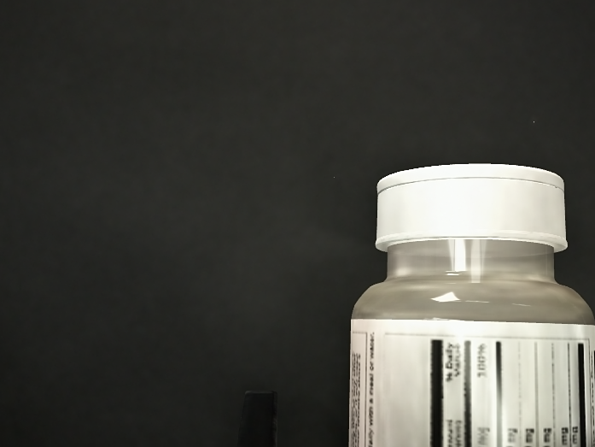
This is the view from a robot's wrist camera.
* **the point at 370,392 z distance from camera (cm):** 13.8
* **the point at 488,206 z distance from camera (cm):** 13.5
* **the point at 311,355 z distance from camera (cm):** 17.5
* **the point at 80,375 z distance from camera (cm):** 17.3
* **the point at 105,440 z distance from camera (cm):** 17.1
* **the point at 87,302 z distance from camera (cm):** 17.6
